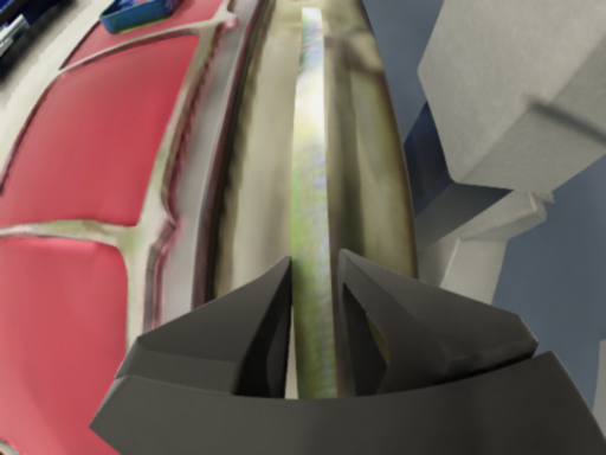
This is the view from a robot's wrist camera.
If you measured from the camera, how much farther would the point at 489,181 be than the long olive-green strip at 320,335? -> approx. 114 mm
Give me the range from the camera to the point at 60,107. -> approx. 172 mm
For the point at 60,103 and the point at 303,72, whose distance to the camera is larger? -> the point at 60,103
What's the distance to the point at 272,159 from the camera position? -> approx. 169 mm
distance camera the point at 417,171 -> approx. 332 mm
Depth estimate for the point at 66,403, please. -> approx. 94 mm
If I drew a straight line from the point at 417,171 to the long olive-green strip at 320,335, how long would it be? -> approx. 303 mm
